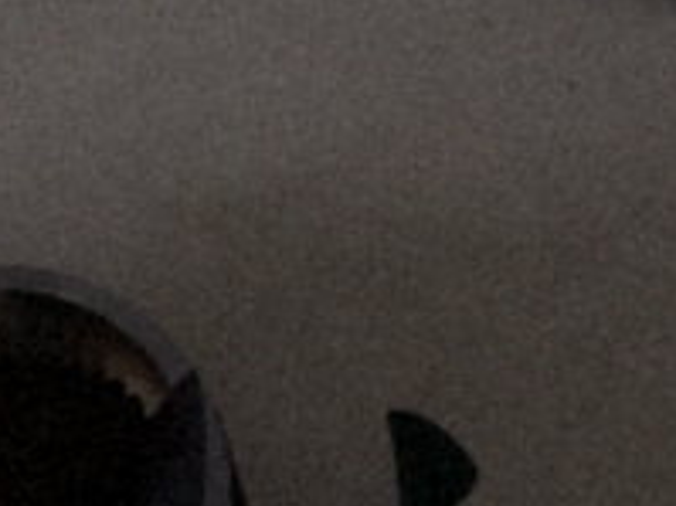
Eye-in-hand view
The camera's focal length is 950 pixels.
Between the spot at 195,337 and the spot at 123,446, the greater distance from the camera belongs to the spot at 195,337.
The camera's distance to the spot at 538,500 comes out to 16.4 centimeters.
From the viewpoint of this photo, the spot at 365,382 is 16.9 centimeters away.
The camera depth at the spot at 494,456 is 16.7 centimeters.
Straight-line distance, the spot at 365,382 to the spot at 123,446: 7.2 centimeters.
